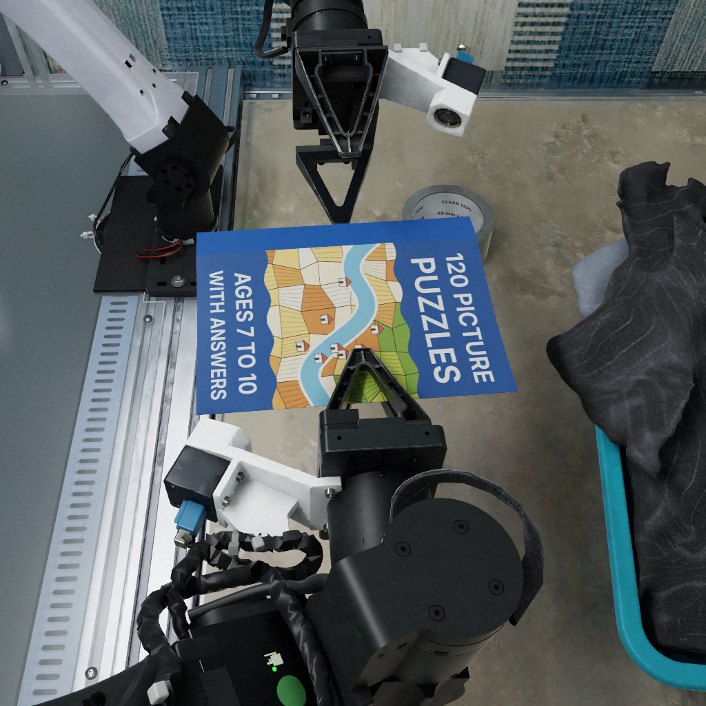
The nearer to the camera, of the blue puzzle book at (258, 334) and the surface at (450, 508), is the surface at (450, 508).
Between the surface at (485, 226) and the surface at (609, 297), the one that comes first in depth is the surface at (609, 297).
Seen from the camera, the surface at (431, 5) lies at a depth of 0.995 metres.
